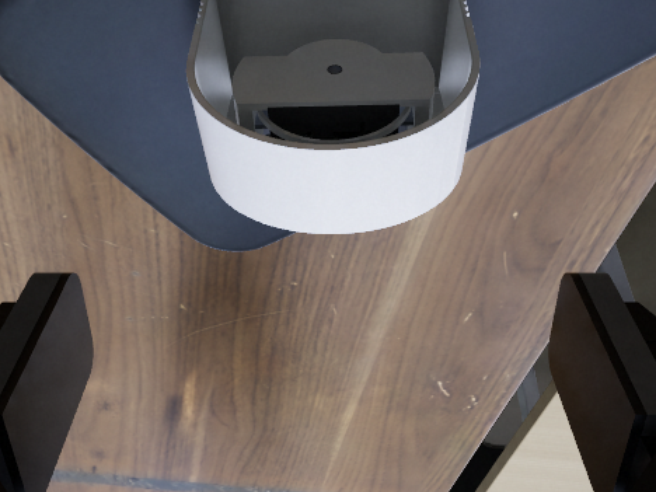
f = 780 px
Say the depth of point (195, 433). The distance between the lens and point (195, 433) is 605 millimetres.
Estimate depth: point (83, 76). Looking through the camera, point (83, 76) is about 277 millimetres away.
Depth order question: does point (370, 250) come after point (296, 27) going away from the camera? yes
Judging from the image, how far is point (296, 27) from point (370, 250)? A straight line from point (296, 27) to point (370, 250) would be 210 millimetres long.
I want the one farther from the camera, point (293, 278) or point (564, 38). Out of point (293, 278) and point (564, 38), the one further from the camera is point (293, 278).
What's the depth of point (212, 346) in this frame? As far as I can tell, point (212, 346) is 522 millimetres from the camera.
